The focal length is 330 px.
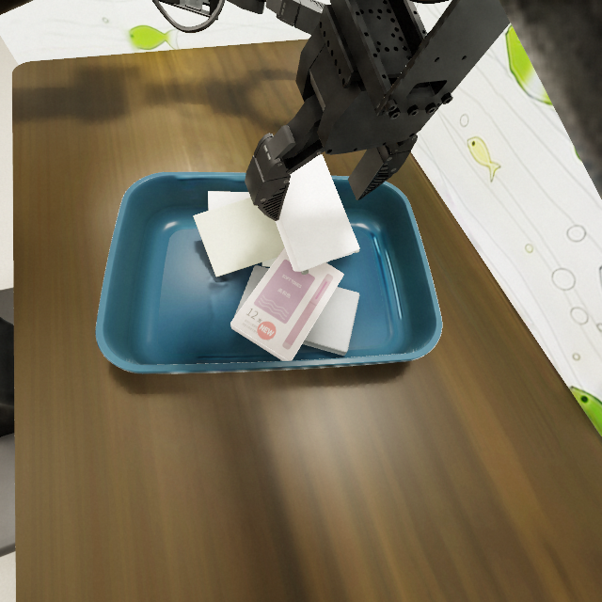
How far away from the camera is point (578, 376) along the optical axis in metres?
0.394

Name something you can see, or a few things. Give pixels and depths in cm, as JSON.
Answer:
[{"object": "pink highlighter set box", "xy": [293, 313], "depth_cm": 35.2}]

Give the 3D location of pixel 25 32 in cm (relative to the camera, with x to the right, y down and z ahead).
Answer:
(-45.2, -44.1, 53.5)

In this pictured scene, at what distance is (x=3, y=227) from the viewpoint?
1241 millimetres

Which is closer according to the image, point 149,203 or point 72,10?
point 149,203

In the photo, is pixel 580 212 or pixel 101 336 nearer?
pixel 101 336

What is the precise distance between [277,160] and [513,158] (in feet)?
1.073

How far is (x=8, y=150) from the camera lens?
1402 millimetres

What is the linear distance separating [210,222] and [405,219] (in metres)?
0.242

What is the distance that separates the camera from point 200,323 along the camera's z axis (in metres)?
0.385

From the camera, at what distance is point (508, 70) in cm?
36.5

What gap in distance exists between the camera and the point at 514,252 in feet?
1.405

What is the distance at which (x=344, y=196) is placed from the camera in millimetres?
444

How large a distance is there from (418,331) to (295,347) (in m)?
0.147

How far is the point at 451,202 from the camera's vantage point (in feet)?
1.676

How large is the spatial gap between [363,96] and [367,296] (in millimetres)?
272

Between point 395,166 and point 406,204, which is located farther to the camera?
point 406,204

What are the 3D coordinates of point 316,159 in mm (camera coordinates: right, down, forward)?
(18, -162, 374)
